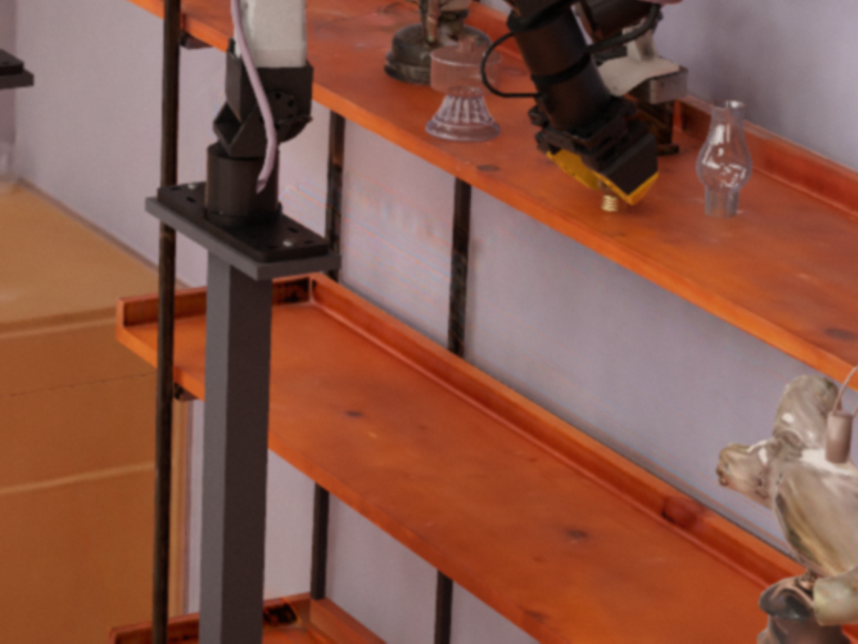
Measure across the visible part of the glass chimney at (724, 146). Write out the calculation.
True span ≈ 10.6 cm
Edge pixels: (724, 99), (724, 218)
Span in pixels = 218 - 99 = 119 px
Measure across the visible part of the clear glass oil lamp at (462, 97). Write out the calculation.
True span ≈ 9.8 cm
Edge pixels: (462, 38), (462, 141)
Span in pixels = 141 - 38 = 103 px
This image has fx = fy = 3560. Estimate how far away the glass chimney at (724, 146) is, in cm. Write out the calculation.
Depth = focal length * true span / span in pixels = 3560 * 10.6 / 119 = 317.1 cm
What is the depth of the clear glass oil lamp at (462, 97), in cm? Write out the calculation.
Depth = focal length * true span / span in pixels = 3560 * 9.8 / 103 = 338.7 cm
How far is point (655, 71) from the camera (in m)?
3.122
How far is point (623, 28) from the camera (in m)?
3.081
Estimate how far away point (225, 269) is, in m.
3.054
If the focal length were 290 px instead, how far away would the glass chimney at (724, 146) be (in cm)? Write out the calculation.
Depth = focal length * true span / span in pixels = 290 * 10.6 / 119 = 25.8 cm
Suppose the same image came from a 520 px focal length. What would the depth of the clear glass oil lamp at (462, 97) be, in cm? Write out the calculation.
Depth = focal length * true span / span in pixels = 520 * 9.8 / 103 = 49.5 cm
